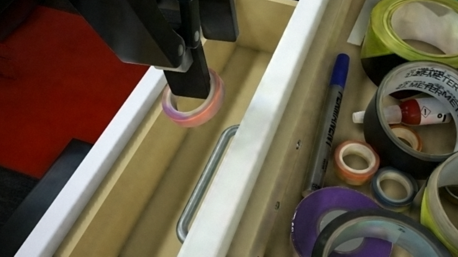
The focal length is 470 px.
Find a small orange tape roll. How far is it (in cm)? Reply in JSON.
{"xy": [369, 152], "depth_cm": 39.0}
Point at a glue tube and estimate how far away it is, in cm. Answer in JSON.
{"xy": [426, 106], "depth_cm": 41.7}
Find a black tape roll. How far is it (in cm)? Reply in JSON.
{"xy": [451, 81], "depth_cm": 38.7}
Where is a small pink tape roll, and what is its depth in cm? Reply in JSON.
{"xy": [195, 116], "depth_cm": 24.2}
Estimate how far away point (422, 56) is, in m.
0.419
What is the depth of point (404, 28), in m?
0.496
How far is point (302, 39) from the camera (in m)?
0.346
